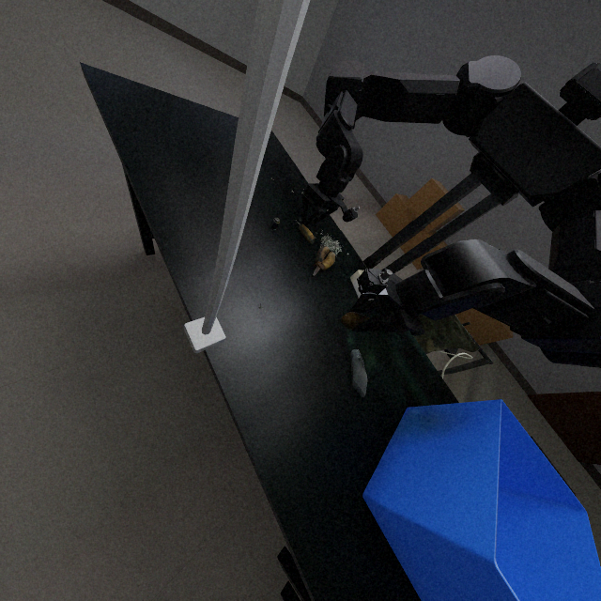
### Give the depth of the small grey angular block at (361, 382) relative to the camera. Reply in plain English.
Somewhere near 0.408 metres.

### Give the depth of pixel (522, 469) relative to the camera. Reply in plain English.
Somewhere near 0.338 metres.

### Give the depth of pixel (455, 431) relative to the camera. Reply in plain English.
Somewhere near 0.326 metres.

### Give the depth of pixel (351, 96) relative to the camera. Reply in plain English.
Somewhere near 0.454 metres.

